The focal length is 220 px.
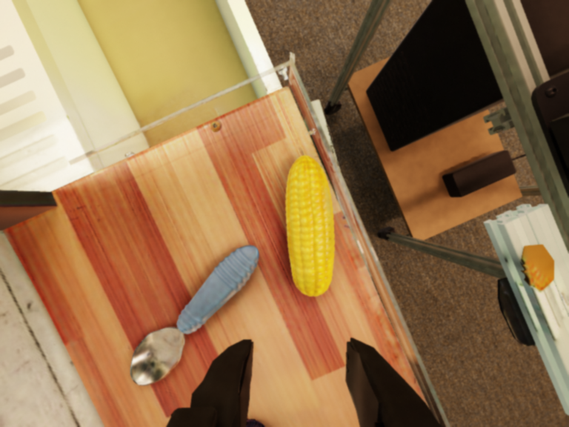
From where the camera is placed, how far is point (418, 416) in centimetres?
6.4

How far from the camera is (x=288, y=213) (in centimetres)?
14.4

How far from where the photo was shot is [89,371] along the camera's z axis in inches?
6.68

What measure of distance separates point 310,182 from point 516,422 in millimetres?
1203

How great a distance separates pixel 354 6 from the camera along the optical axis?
0.667 m

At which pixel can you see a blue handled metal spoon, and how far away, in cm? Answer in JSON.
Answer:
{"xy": [241, 267], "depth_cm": 15.4}

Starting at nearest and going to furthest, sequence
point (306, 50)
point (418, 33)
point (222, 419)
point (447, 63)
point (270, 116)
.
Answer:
point (222, 419)
point (270, 116)
point (447, 63)
point (418, 33)
point (306, 50)

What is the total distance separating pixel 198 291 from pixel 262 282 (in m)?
0.046

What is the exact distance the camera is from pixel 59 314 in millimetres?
168

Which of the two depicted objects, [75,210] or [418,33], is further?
[418,33]

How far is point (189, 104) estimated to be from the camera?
0.864 feet

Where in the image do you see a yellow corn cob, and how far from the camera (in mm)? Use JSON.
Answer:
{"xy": [310, 266], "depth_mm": 138}

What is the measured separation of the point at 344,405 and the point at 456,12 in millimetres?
436

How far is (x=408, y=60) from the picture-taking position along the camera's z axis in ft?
1.162

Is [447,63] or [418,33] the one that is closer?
[447,63]

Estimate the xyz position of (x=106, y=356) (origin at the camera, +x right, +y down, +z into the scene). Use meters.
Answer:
(-0.140, 0.112, 0.169)

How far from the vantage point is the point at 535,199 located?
2.279ft

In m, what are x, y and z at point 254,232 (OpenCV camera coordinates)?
(-0.023, 0.015, 0.166)

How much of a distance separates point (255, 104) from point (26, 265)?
0.215 m
